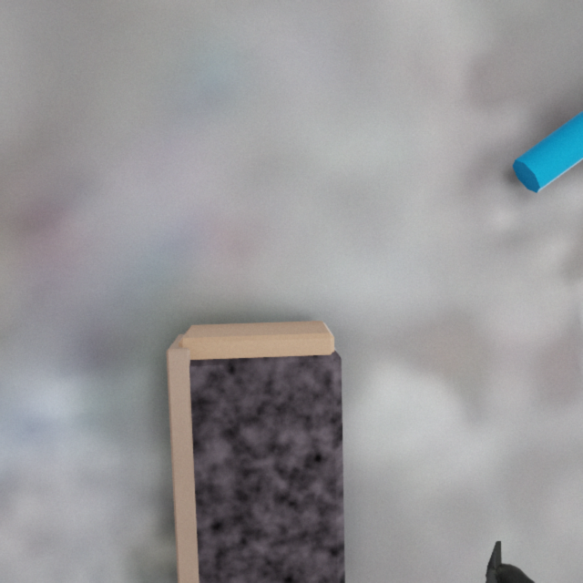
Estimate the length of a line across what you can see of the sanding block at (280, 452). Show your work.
Actual size ≈ 3.9 cm
Edges: (171, 455), (342, 451)
Apparent size = sqrt((342 - 171)^2 + (455 - 451)^2) = 171 px
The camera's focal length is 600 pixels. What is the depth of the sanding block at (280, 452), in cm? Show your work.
Distance = focal length * actual size / apparent size = 600 * 3.9 / 171 = 13.7 cm
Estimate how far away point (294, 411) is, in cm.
13.6
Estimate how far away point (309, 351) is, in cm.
13.5
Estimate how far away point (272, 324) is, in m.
0.15
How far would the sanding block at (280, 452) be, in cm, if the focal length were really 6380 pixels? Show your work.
Distance = focal length * actual size / apparent size = 6380 * 3.9 / 171 = 145.5 cm
